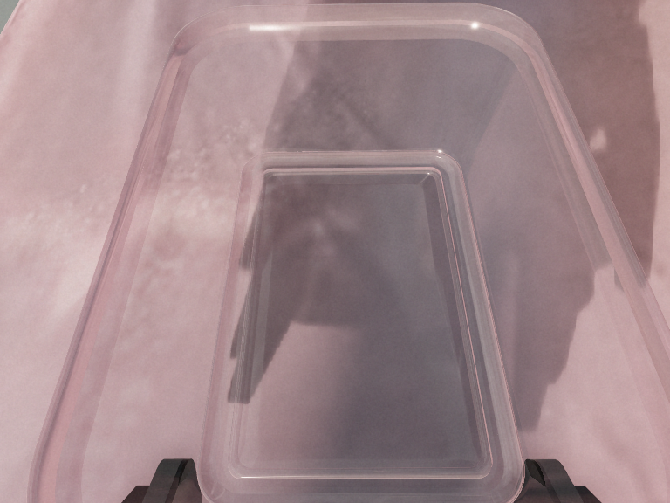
Checking: how far is point (532, 464) from my camera right now?
Answer: 9.6cm
Checking: how far is point (544, 485) from my camera right now?
Answer: 9.1cm
Checking: how far is point (191, 466) from my camera right now?
Answer: 9.9cm
Checking: how far is point (192, 460) from my camera right now?
Answer: 10.0cm
